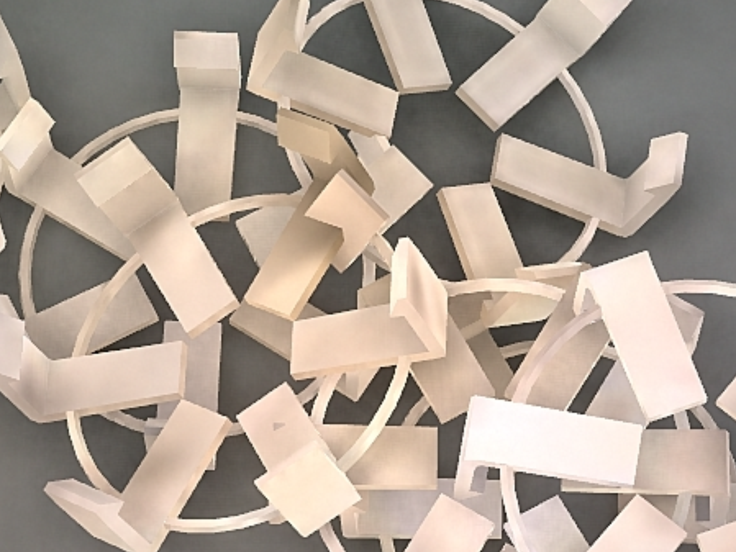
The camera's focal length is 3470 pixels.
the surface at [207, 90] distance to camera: 50.4 cm.
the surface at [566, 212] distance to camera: 49.4 cm.
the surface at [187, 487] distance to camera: 45.6 cm.
